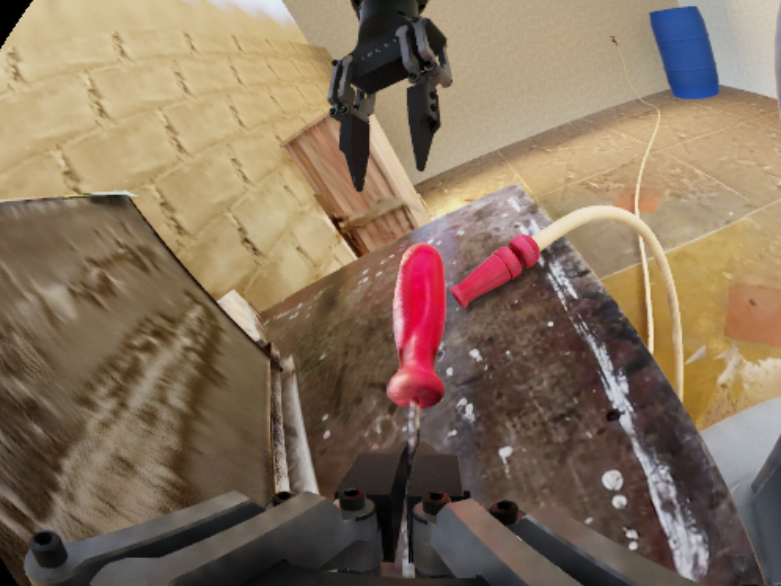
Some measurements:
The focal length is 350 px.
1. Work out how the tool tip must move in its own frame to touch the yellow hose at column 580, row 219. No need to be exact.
It's 16 cm right, 15 cm up and 21 cm forward.
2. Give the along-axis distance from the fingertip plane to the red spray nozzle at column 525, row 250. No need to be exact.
20 cm along the approach axis.
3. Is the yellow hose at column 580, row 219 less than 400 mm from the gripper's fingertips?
yes
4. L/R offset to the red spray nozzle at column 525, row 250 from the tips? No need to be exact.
My estimate is 9 cm right.
